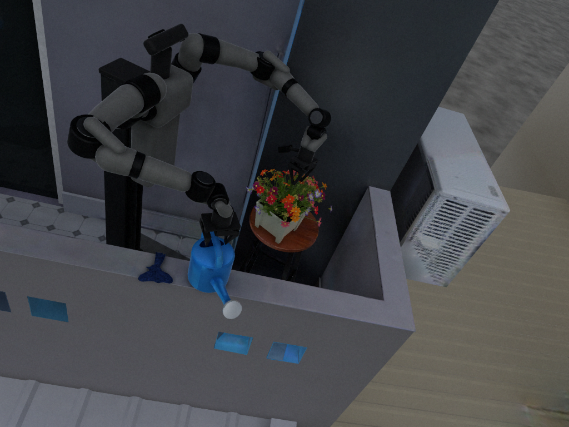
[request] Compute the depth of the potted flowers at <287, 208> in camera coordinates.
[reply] 5.3 feet.
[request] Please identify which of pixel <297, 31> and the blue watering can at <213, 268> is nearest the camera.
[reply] Closer: the blue watering can at <213, 268>
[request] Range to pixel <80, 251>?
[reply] Around 4.5 feet.
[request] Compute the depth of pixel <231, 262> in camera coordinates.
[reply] Pixel <231, 262> sits about 4.4 feet away.
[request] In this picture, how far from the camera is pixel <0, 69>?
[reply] I'd estimate 6.6 feet.
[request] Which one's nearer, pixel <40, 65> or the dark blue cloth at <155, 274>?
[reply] The dark blue cloth at <155, 274>, I think.
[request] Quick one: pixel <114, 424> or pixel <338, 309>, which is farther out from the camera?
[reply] It would be pixel <114, 424>.
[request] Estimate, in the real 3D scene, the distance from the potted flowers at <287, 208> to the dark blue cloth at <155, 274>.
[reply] approx 1.7 feet
